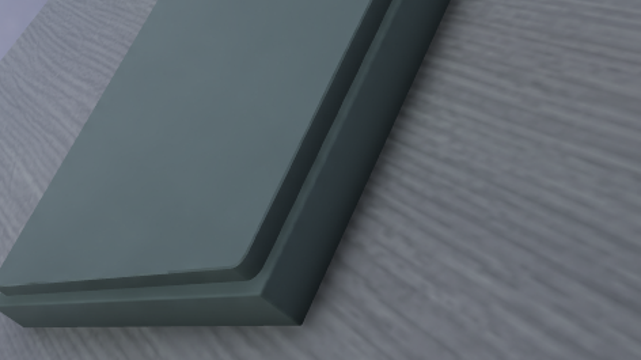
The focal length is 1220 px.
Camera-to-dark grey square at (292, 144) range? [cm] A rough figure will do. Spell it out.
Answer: twenty-five centimetres
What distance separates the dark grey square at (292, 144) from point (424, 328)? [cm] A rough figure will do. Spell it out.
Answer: five centimetres
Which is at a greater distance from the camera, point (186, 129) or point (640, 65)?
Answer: point (186, 129)
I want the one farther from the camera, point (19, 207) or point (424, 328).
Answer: point (19, 207)
